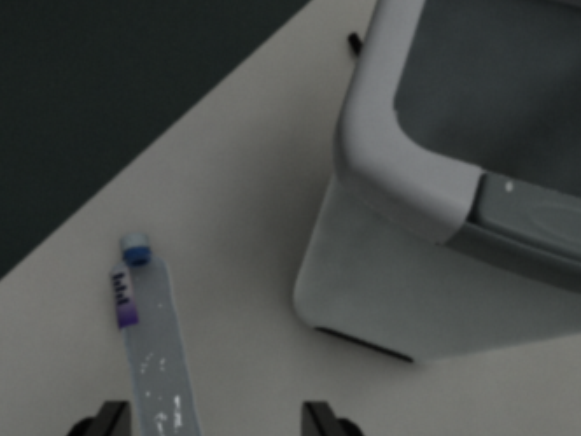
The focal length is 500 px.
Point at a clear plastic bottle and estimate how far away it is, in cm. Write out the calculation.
Position in the image: (140, 305)
Opposite edges: (129, 372), (186, 361)
Span in pixels = sqrt((186 - 129)^2 + (372 - 361)^2) = 58 px
Actual span ≈ 5.3 cm
Distance = focal length * actual span / span in pixels = 500 * 5.3 / 58 = 45.7 cm
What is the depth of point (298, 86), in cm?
59.4
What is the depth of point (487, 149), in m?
0.471
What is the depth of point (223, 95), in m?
0.593
